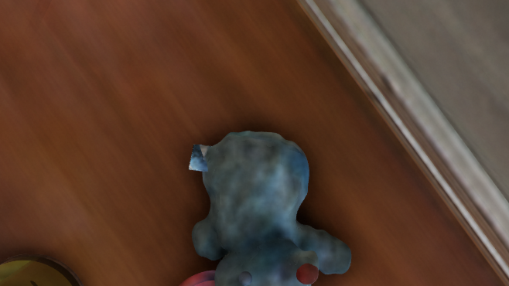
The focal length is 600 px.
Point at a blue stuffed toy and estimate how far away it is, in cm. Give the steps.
Pixel: (274, 260)
Endpoints: (192, 230), (351, 252)
Span in pixels = sqrt((351 - 192)^2 + (252 - 230)^2) = 161 px
Real span ≈ 5.6 cm
Distance from the camera = focal length * real span / span in pixels = 600 * 5.6 / 161 = 20.9 cm
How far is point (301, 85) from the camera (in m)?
0.22
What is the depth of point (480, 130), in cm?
16.5
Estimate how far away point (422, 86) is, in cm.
18.6
